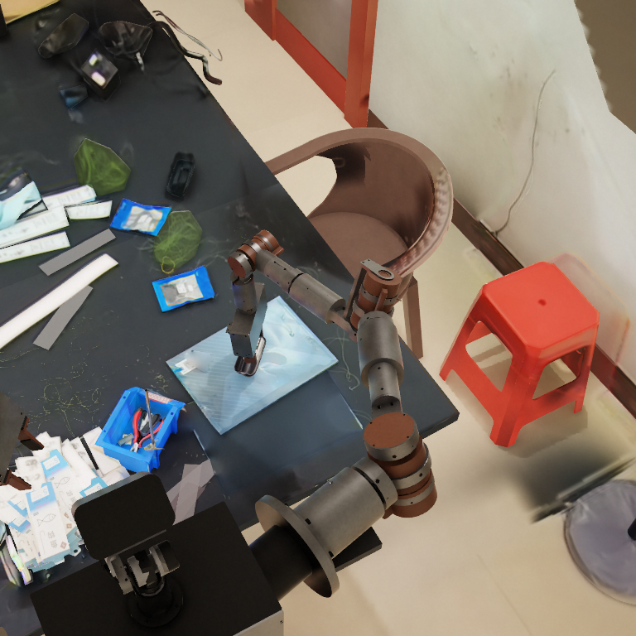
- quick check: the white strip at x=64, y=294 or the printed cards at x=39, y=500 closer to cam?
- The printed cards.
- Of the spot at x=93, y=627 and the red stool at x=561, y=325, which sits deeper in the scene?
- The red stool at x=561, y=325.
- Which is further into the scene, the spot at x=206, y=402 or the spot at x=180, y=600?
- The spot at x=206, y=402.
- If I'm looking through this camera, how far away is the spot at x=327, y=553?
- Approximately 1.34 meters.
